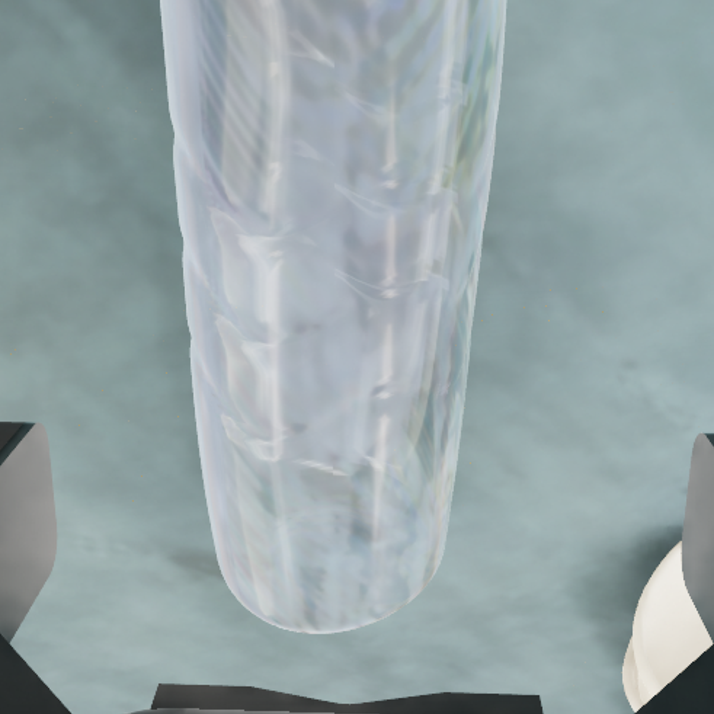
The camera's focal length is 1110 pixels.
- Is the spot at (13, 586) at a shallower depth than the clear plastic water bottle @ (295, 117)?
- Yes
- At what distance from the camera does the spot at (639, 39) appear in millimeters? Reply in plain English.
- From where the picture was taken, the spot at (639, 39) is about 215 mm away.
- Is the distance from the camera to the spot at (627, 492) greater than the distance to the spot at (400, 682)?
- No
